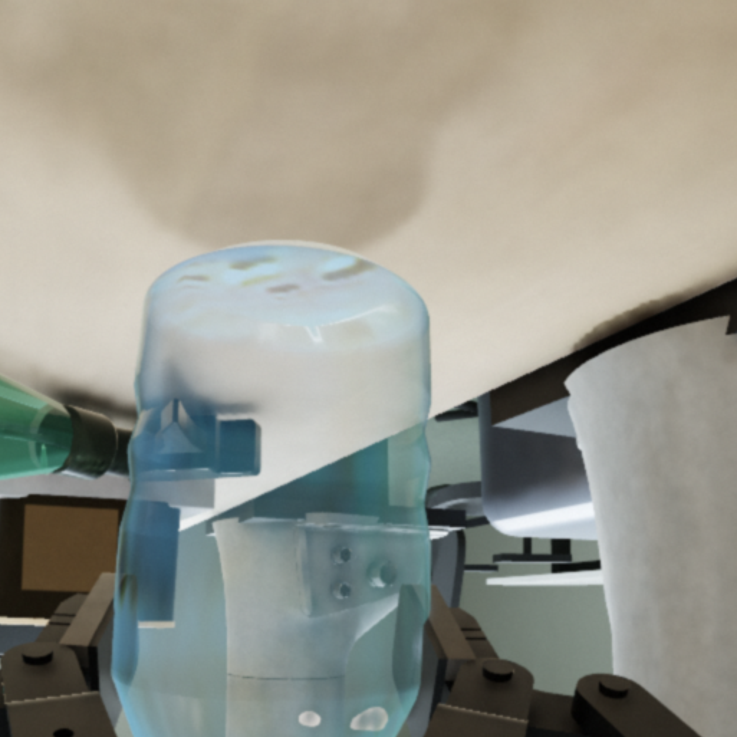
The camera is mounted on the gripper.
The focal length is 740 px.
<question>How far away does pixel (322, 187) sit from the point where this was shot?</question>
<answer>15.6 centimetres or so.</answer>
<question>Is the clear bottle at pixel (288, 338) farther from the camera than pixel (635, 701), or is it the other way around?</question>
<answer>The clear bottle at pixel (288, 338) sits farther back.</answer>
<question>How far apart, point to point, are pixel (322, 187) and the clear bottle at pixel (288, 338)?</question>
<answer>Around 4.7 centimetres, point to point.</answer>
<question>distance from camera to pixel (694, 588)?</question>
<answer>The depth is 19.6 centimetres.</answer>
<question>Measure how much further back pixel (493, 418) is relative to pixel (535, 331).</question>
<answer>The gap is 6.0 centimetres.</answer>
<question>Say whether pixel (727, 604) is located less than 40 centimetres from the camera that shot this. Answer yes or no.</question>
<answer>Yes</answer>
<question>Say whether pixel (632, 454) is located less than 50 centimetres from the camera that shot this. Answer yes or no.</question>
<answer>Yes</answer>
